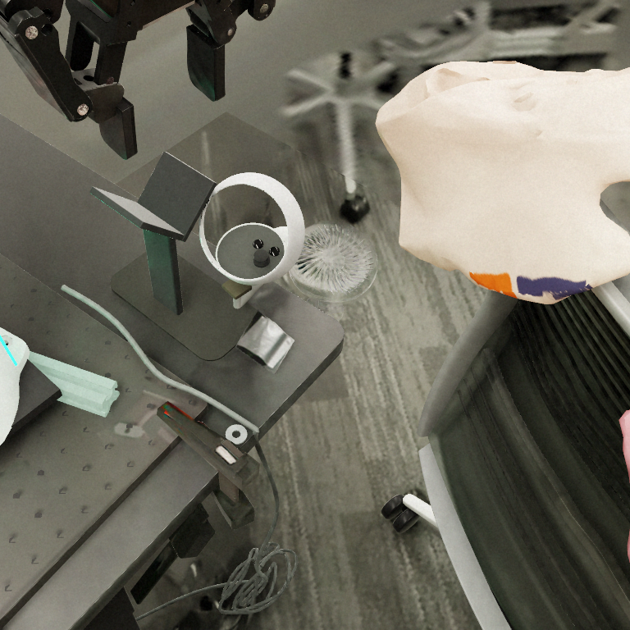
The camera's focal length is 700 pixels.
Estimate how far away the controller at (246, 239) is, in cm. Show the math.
Real size ≈ 9.7 cm
Opposite edges: (227, 277), (278, 181)
Size in pixels = √((278 − 227)² + (277 − 181)²) = 109 px
Distance from the camera = focal length × real size ÷ size in pixels = 700 × 9.7 ÷ 109 = 62.3 cm
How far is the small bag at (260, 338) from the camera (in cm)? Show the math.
Real size ≈ 5.0 cm
Opposite edges: (245, 328), (286, 355)
Size in pixels = √((286 − 245)² + (355 − 328)²) = 49 px
Distance from the camera = focal length × real size ÷ size in pixels = 700 × 5.0 ÷ 49 = 71.4 cm
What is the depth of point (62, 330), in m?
0.669
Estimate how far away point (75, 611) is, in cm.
52.2
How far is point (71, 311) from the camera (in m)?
0.684
